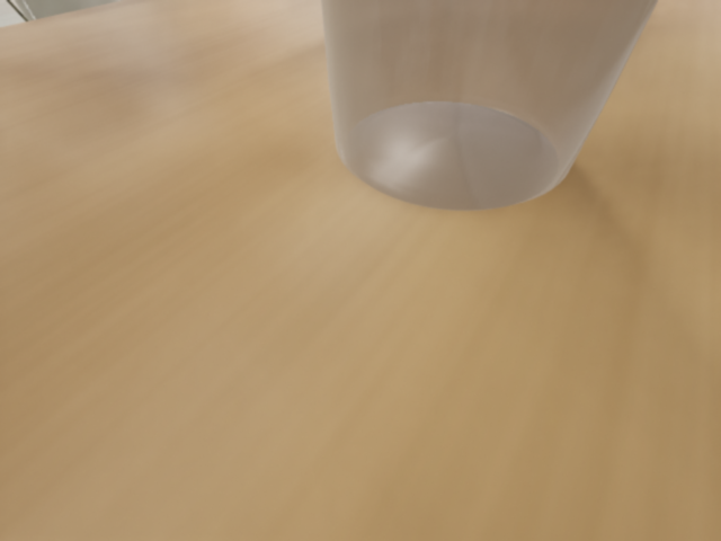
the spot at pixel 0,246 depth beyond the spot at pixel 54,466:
3.0 centimetres
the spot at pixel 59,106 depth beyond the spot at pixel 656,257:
5.6 centimetres
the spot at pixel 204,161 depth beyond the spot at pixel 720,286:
3.4 centimetres
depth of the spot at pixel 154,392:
5.4 centimetres
